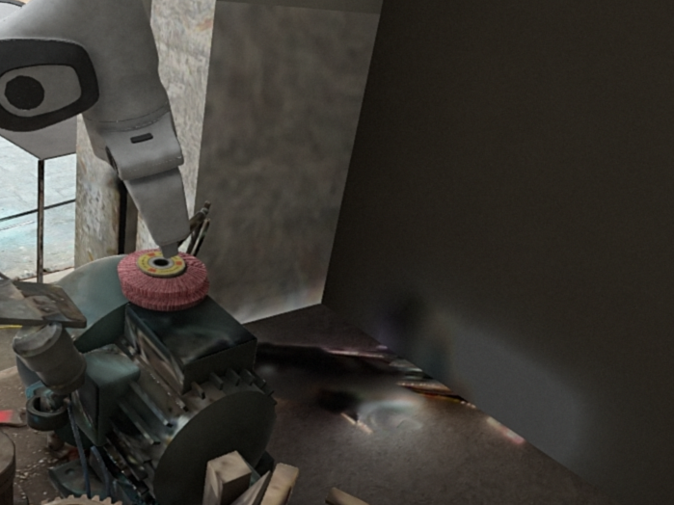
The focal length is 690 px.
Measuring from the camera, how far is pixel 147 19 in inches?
26.70

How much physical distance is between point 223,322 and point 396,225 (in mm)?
434

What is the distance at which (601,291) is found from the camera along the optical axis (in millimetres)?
932

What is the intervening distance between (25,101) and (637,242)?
0.725m

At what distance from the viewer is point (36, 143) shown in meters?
1.318

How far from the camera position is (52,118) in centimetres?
65.4

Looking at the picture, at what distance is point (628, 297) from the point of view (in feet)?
2.979

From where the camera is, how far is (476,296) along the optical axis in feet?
3.525

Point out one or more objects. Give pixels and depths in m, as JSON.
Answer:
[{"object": "small yellow disc", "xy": [142, 262], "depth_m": 0.837}, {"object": "pink flap disc", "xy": [193, 280], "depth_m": 0.830}]

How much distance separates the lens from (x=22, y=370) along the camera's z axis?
845mm

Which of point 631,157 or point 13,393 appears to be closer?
point 631,157

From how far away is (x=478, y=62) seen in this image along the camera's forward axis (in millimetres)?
976

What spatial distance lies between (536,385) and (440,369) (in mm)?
177

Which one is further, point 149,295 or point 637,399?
point 637,399

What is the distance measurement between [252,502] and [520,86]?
64.3 centimetres

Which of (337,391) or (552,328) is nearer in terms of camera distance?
(552,328)

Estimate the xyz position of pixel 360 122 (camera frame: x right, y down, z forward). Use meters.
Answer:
(0.039, -0.217, 1.152)

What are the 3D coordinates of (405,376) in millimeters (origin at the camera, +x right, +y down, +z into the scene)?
(116, 208, 1167)
